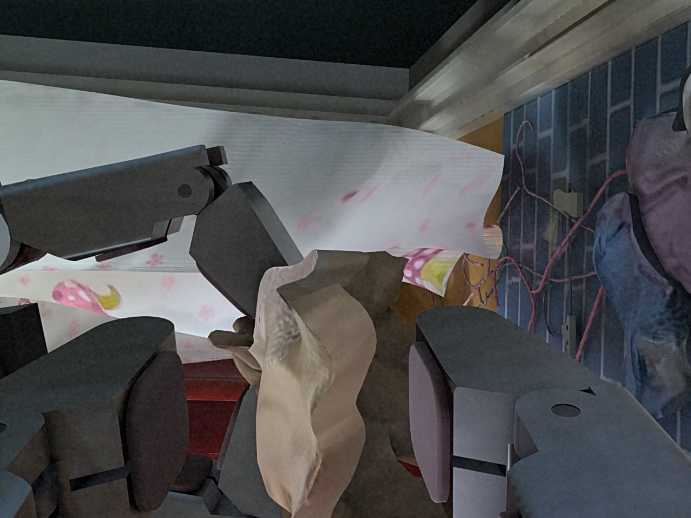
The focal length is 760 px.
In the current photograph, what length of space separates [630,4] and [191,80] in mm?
966

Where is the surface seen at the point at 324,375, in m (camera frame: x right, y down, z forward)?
(-0.005, 0.029, 0.186)

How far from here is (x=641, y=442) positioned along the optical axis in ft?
0.398

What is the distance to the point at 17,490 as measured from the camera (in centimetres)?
11.5

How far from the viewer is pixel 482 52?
0.882 metres

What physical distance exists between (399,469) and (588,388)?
5.06 inches

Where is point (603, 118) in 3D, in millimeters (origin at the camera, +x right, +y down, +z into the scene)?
(222, -121, 652)

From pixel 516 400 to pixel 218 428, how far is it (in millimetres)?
853

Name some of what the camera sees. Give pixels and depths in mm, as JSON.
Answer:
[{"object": "olive-green clothes hanger", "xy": [569, 332], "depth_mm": 673}, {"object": "pink wire hanger", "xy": [494, 284], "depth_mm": 850}]

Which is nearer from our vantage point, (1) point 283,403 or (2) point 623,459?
(2) point 623,459

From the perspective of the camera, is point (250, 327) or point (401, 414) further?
point (401, 414)

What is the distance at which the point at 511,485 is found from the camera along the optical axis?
113 millimetres

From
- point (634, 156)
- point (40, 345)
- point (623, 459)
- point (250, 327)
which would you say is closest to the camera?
point (623, 459)

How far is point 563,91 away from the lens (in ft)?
2.402

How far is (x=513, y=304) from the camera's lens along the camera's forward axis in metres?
0.845

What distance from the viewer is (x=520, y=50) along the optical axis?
0.798 metres

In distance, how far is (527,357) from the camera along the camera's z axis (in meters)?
0.158

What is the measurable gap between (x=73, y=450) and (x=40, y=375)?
2.1 cm
